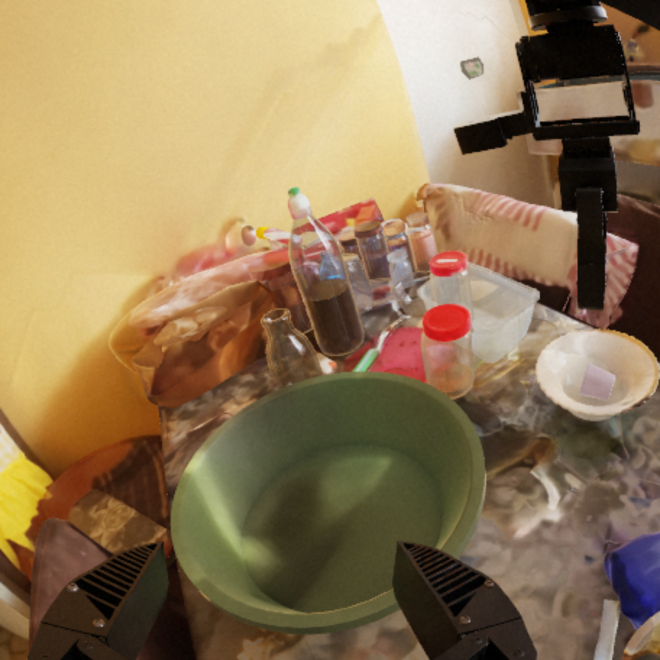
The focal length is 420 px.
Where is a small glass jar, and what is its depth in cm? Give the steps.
Pixel: (293, 361)
Opposite edges: (266, 353), (308, 339)
Size in pixels = √((308 - 266)² + (353 - 339)²) = 44 px
Actual size ≈ 5.9 cm
Depth = focal length · actual size / size in pixels = 420 · 5.9 / 44 = 56.3 cm
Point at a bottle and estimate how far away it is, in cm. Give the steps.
Pixel: (322, 282)
Opposite edges: (302, 218), (347, 353)
Size in pixels = √((347 - 302)² + (353 - 218)²) = 142 px
Actual size ≈ 22.0 cm
Depth = focal length · actual size / size in pixels = 420 · 22.0 / 142 = 65.1 cm
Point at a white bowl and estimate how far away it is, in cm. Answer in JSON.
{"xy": [639, 371], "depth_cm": 34.0}
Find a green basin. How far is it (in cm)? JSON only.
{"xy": [405, 460], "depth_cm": 41.9}
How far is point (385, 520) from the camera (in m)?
0.36
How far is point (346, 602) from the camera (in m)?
0.29
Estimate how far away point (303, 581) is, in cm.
32.8
